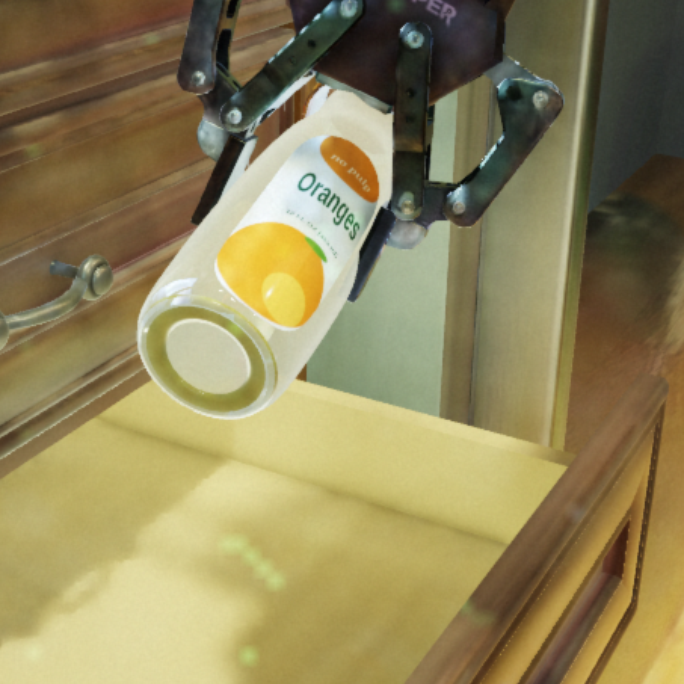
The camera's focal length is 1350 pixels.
* **measured depth of the juice bottle at column 249, row 266:** 0.45m
* **depth reading for the spot at pixel column 70, row 129:** 0.63m
* **the spot at pixel column 342, row 203 depth value:** 0.49m
* **closer to viewer the spot at pixel column 447, row 21 vs the spot at pixel column 27, row 252:** the spot at pixel column 447, row 21
* **front-most of the spot at pixel column 3, row 114, the spot at pixel column 266, row 308:** the spot at pixel column 266, row 308
* **real distance the juice bottle at column 249, row 266 to the spot at pixel column 189, row 586:** 0.35m
* **the spot at pixel column 189, row 586 depth:** 0.76m
* **line length the spot at pixel column 3, row 114 to the spot at pixel column 447, row 21:** 0.22m
